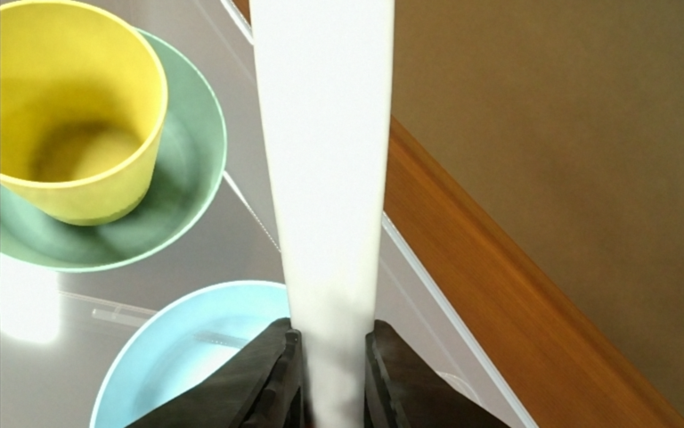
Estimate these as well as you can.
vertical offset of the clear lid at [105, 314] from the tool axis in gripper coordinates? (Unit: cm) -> 7.6 centimeters down
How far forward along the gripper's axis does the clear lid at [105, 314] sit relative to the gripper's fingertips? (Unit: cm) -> roughly 12.5 centimeters
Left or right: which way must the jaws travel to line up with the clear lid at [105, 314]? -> left
